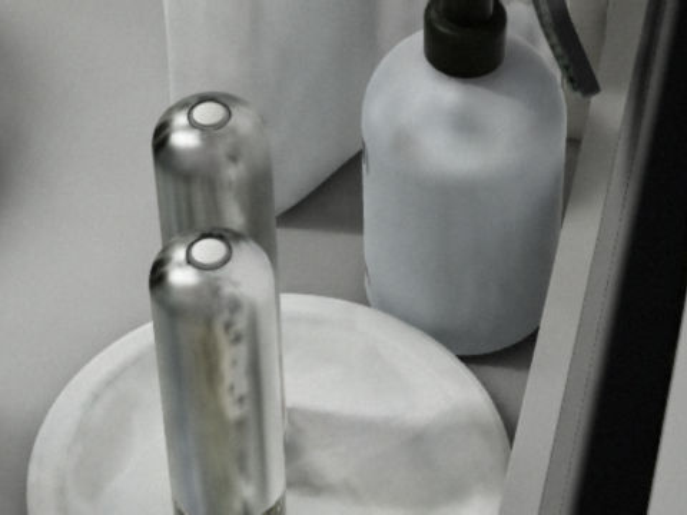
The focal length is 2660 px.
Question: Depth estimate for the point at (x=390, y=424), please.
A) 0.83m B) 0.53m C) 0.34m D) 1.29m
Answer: D)

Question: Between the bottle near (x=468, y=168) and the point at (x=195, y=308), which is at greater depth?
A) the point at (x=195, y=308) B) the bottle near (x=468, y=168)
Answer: B)

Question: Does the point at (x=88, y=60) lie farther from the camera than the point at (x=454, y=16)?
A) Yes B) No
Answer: A)

